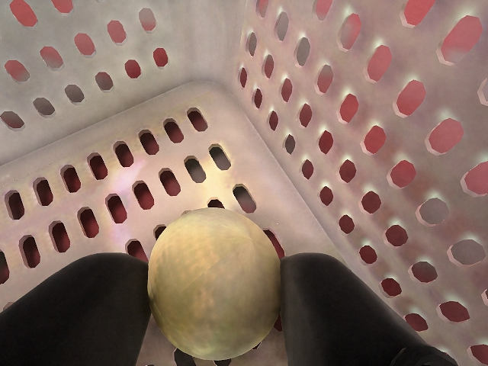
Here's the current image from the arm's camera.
Prompt: With 2.1 cm more along my pointing direction, would I still be short of the perforated plastic basket located at (191, 79)?
Response: yes

Prompt: Give the two-axis move, ignoring depth, that centers the gripper on the perforated plastic basket located at (191, 79). (in centimetres) No need to be exact.
Response: left 1 cm, up 5 cm

